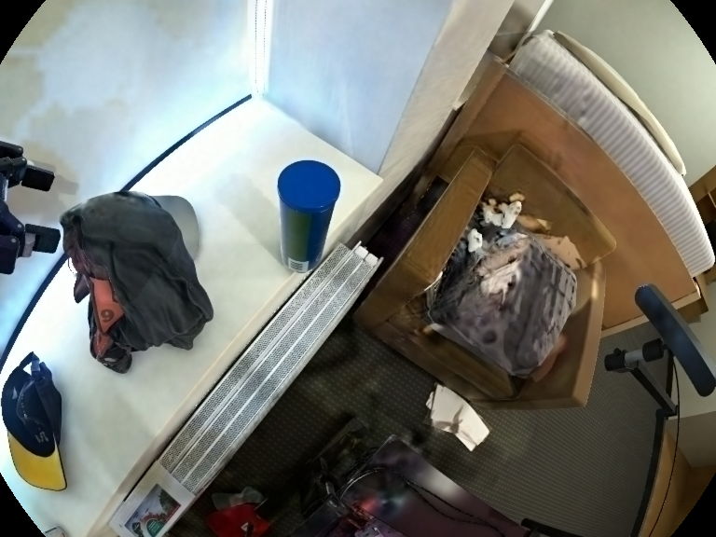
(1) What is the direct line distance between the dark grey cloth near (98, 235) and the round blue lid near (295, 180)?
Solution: around 23.4 cm
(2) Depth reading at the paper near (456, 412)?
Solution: around 121.5 cm
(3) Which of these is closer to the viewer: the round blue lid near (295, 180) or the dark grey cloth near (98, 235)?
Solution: the dark grey cloth
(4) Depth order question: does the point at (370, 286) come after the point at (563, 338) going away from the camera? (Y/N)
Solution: Y
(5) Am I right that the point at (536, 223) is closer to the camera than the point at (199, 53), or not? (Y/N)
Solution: N
